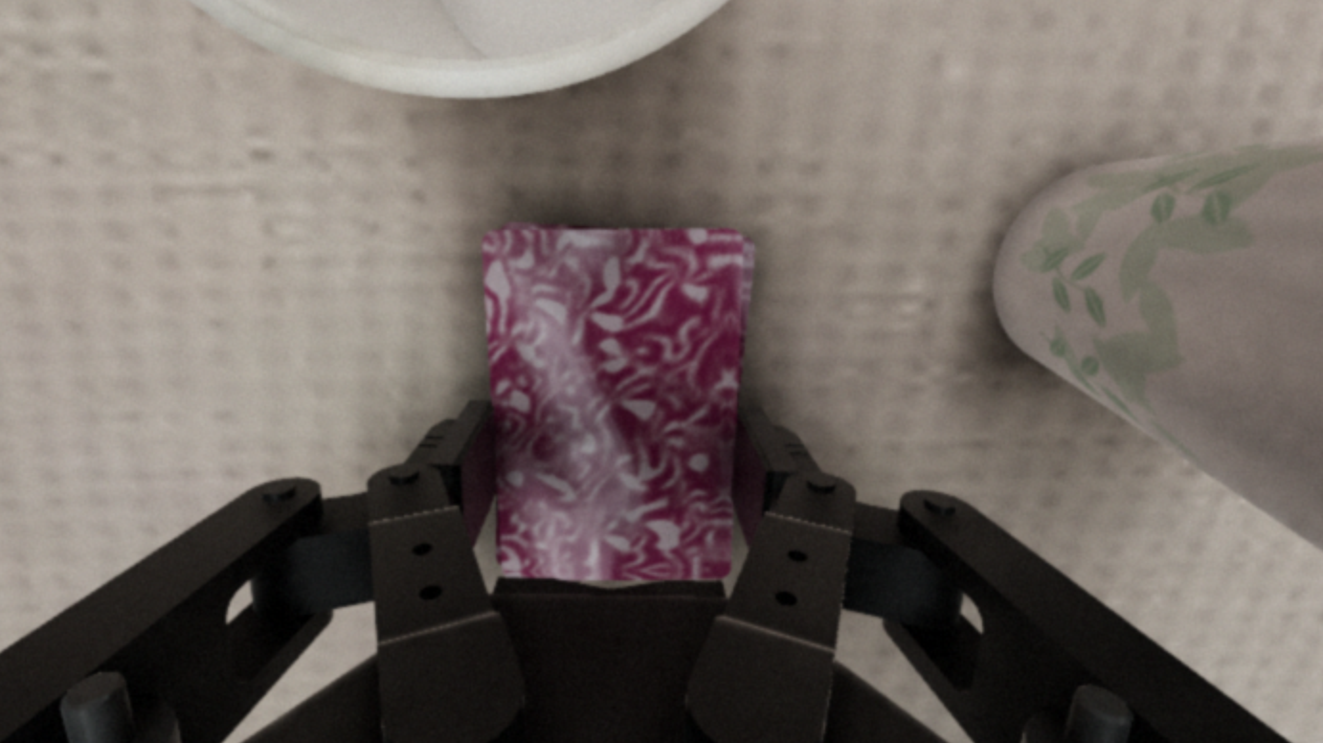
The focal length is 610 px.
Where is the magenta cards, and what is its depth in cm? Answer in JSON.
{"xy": [648, 491], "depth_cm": 14.8}
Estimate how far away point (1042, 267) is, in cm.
12.8
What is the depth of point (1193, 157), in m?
0.11
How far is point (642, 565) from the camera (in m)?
0.15
